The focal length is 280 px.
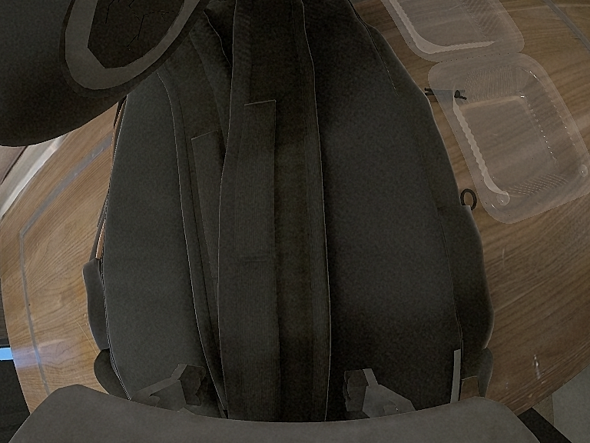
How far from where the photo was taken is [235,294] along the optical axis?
0.453 feet

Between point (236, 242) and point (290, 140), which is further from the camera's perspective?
point (290, 140)

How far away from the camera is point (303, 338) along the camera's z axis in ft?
0.433

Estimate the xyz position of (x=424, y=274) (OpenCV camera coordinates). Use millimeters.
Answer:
(77, 32, 149)

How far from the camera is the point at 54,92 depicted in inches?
1.53

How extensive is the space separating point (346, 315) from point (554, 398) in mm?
1471

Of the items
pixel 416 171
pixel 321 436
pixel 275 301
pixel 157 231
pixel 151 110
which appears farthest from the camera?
pixel 151 110

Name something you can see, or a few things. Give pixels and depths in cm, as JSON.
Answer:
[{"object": "clear clamshell container", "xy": [526, 175], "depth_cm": 18.2}]

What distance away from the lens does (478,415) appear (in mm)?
72

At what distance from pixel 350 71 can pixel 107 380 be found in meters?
0.324

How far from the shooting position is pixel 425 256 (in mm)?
151

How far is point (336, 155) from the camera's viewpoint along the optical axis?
179 millimetres

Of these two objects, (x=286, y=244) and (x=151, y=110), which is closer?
(x=286, y=244)

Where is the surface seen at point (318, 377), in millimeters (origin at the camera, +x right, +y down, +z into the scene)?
(12, 80, 127)

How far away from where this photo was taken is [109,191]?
20.9 cm

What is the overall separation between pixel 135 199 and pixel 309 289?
0.530ft

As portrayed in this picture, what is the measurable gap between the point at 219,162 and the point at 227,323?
10.9 centimetres

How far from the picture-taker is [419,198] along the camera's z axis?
155 mm
